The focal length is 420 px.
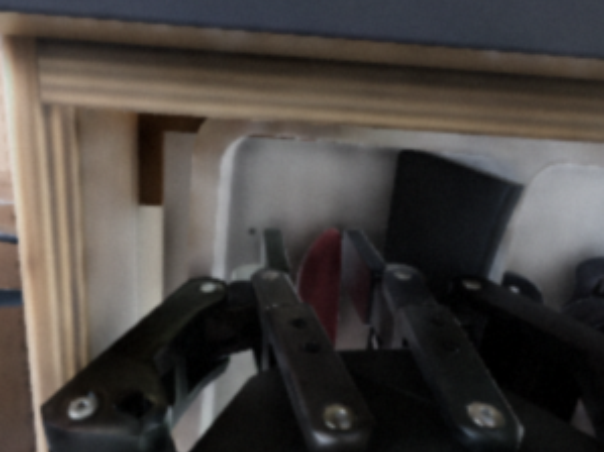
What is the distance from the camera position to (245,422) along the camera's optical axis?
0.260 ft

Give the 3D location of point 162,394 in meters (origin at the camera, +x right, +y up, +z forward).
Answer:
(-0.028, -0.033, 0.079)

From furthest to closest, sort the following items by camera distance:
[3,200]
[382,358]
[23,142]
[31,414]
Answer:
1. [3,200]
2. [31,414]
3. [382,358]
4. [23,142]

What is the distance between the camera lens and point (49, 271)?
0.08 metres

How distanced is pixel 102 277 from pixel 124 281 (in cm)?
2.1

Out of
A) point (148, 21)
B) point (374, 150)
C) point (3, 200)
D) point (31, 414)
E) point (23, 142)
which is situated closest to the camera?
point (148, 21)

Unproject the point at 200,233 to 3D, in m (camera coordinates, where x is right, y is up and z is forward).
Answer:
(-0.031, -0.002, 0.121)

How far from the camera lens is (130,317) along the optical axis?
120mm

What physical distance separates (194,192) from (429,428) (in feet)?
0.26

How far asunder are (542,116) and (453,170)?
0.195ft

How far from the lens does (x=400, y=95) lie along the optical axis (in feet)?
0.26

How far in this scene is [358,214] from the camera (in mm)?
175

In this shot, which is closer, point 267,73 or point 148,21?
point 148,21

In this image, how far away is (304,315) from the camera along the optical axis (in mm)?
99

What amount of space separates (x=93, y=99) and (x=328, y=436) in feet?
0.23

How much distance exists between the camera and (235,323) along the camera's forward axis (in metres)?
0.12

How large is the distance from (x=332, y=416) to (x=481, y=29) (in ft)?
0.20

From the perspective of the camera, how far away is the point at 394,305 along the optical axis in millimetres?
116

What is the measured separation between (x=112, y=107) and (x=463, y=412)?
3.22 inches

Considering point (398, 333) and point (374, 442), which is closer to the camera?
point (374, 442)

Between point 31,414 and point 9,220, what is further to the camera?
point 9,220

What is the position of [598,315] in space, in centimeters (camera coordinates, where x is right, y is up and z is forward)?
(11.1, -3.4, 17.3)

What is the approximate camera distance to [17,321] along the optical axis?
0.35 m
